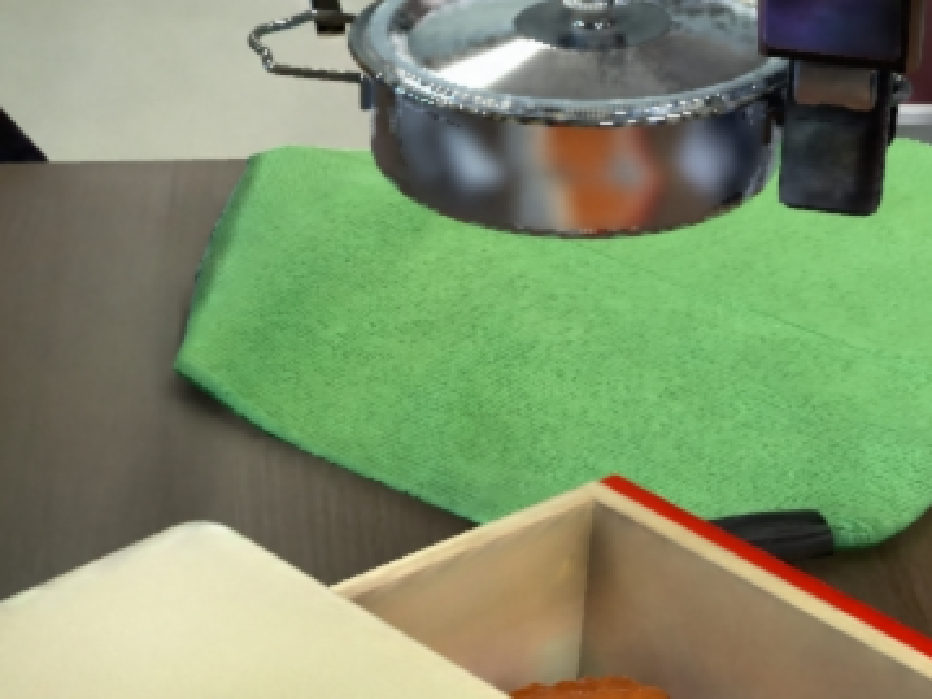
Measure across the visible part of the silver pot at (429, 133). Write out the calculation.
Actual size ≈ 11.0 cm
Opposite edges: (265, 66), (765, 184)
Apparent size = √((765 - 265)² + (184 - 66)²) = 514 px
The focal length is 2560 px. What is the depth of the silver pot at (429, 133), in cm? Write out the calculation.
Depth = focal length × actual size / apparent size = 2560 × 11.0 / 514 = 54.8 cm
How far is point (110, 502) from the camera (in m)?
0.68
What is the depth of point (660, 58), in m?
0.54
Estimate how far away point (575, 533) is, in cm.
51.4
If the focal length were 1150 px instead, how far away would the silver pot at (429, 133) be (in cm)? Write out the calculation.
Depth = focal length × actual size / apparent size = 1150 × 11.0 / 514 = 24.6 cm
